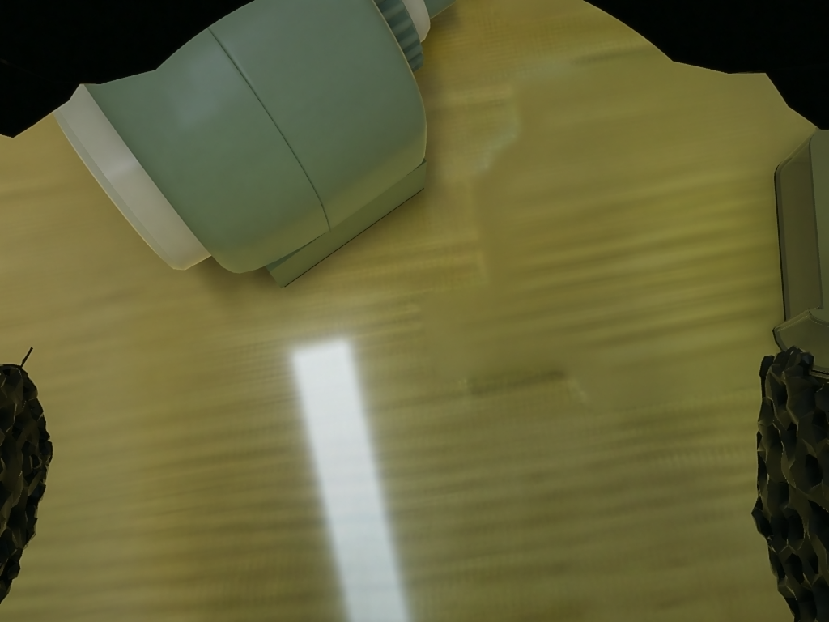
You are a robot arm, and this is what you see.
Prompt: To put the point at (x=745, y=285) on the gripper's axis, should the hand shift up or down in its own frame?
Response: down

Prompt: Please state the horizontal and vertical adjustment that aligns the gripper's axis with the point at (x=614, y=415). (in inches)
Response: 2.1 in to the right / 2.7 in down

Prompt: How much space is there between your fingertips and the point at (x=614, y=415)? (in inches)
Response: roughly 5.8 in

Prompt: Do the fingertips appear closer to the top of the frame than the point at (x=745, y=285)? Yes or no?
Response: no

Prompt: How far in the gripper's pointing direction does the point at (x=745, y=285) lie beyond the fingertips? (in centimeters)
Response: roughly 13.7 cm

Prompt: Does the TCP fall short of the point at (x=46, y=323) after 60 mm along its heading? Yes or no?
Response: yes

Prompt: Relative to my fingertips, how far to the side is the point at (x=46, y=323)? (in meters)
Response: 0.097 m to the left

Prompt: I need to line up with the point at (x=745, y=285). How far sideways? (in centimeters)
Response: 9.0 cm to the right

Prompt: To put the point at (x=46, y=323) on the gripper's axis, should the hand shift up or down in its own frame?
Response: down

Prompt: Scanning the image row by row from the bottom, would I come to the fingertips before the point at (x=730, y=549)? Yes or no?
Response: no

